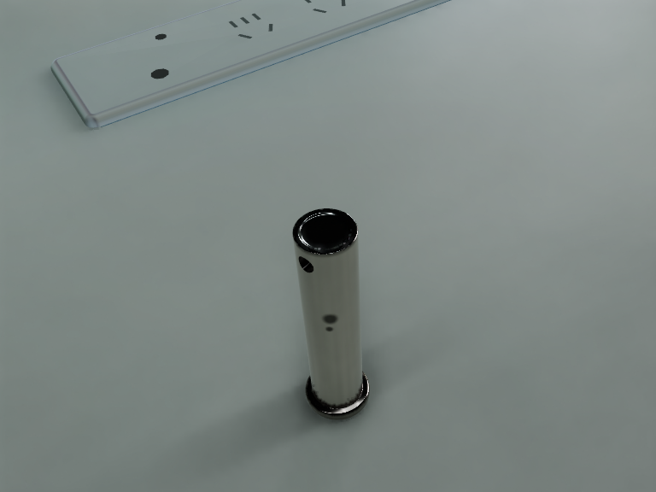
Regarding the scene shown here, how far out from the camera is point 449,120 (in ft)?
0.91

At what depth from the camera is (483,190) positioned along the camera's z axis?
0.810 ft

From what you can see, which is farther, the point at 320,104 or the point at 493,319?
the point at 320,104

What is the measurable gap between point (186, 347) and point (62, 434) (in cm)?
4.1

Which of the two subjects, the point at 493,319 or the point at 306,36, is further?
the point at 306,36

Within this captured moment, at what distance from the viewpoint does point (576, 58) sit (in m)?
0.30

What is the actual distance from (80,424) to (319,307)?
0.271 feet

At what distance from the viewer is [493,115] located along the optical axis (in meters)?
0.28

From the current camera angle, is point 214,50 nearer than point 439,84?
No

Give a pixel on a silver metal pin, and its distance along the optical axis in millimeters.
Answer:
(330,347), 164 millimeters

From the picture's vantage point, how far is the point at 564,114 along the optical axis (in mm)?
276

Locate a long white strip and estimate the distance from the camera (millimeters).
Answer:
(110, 73), 306 millimeters

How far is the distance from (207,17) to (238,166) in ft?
0.37

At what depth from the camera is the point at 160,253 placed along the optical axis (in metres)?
0.23

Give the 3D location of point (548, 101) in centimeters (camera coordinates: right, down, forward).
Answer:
(9.1, -6.0, 28.3)

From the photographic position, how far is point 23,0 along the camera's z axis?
14.68 inches

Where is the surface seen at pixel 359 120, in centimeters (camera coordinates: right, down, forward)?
(1.3, -5.1, 28.0)

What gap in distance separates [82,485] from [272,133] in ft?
0.50

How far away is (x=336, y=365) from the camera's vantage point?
170 mm
